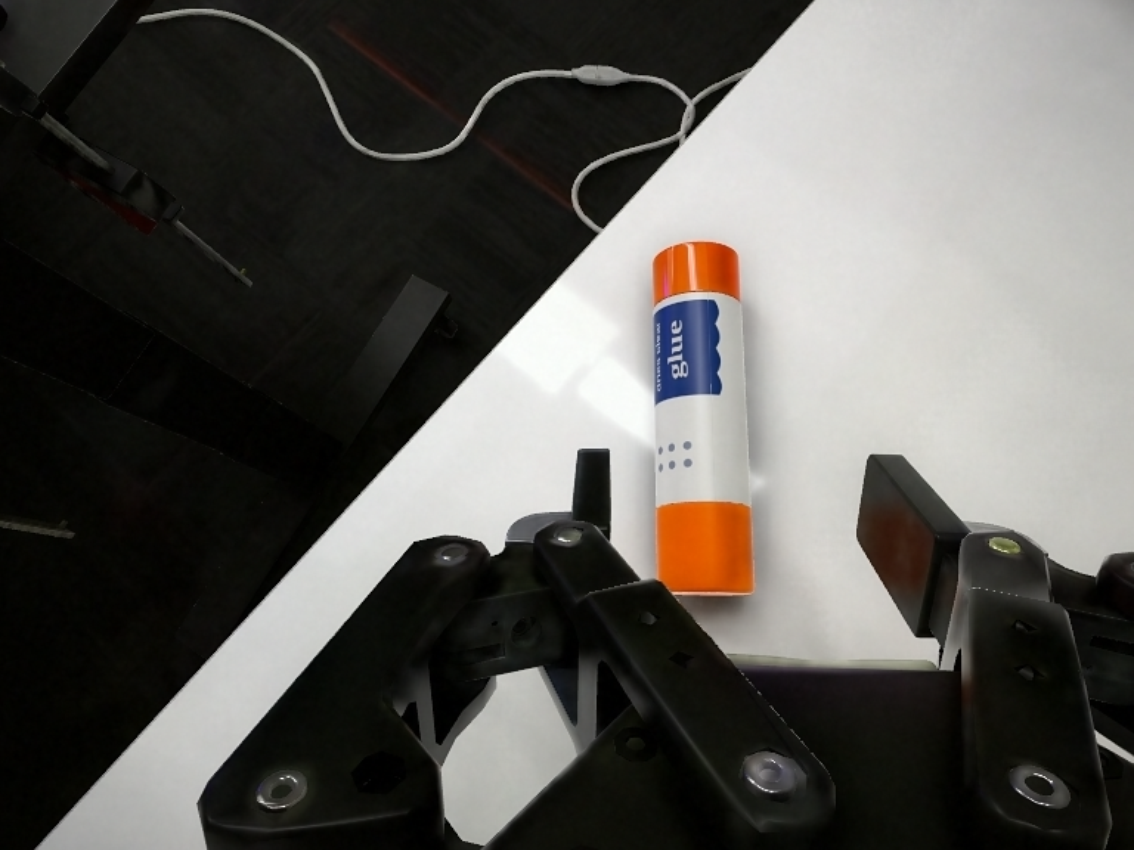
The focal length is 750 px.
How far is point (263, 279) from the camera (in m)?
1.230
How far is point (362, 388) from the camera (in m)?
1.080
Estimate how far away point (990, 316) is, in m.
0.241
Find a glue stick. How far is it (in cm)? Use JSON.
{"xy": [697, 315], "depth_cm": 21.9}
